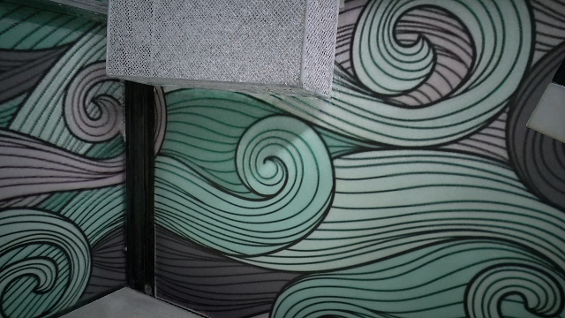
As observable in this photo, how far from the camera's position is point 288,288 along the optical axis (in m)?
0.490

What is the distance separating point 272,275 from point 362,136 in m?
0.213

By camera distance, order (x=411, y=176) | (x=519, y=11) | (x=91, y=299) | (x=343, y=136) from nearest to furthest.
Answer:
(x=519, y=11)
(x=411, y=176)
(x=343, y=136)
(x=91, y=299)

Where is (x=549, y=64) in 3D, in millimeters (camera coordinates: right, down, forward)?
(232, -82, 339)

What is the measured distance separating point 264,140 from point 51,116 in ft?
0.860

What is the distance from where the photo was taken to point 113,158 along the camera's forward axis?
0.559 m

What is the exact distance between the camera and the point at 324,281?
0.465 meters

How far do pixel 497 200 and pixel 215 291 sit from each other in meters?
0.377

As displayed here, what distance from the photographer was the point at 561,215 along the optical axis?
13.66 inches

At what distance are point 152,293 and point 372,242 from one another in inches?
13.56

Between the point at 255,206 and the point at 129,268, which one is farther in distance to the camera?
the point at 129,268

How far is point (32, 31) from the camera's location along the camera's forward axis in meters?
0.447

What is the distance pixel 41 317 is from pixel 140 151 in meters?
0.242

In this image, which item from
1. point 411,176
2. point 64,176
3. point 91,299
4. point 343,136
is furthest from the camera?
point 91,299

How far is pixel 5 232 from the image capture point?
44.8 cm

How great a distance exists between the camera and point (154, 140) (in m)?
0.574

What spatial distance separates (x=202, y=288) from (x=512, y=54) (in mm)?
474

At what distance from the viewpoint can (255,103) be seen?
488 mm

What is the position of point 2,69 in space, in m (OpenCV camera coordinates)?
(-0.306, -0.098, 0.426)

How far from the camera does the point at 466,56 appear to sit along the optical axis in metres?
0.369

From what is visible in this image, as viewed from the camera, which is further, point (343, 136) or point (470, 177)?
point (343, 136)

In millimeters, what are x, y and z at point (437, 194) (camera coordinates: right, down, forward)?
(157, 36, 396)

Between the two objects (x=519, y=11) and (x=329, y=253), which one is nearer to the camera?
(x=519, y=11)
